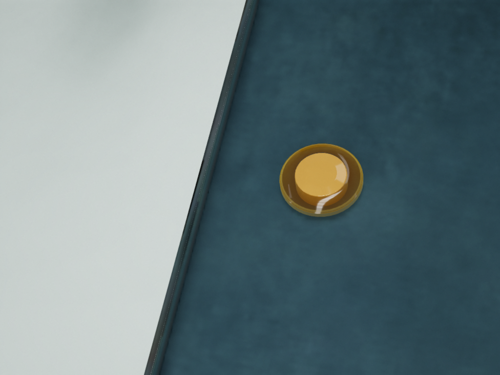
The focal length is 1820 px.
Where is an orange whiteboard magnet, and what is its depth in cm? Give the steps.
Position in the image: (323, 194)
Edge pixels: (279, 180), (363, 180)
Span in the image = 363 - 279 = 84 px
Actual span: about 3.0 cm
Distance from the camera = focal length * actual span / span in the image = 1820 * 3.0 / 84 = 65.0 cm
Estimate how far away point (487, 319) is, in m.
0.623
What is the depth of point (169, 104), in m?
0.672
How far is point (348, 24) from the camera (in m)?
0.696
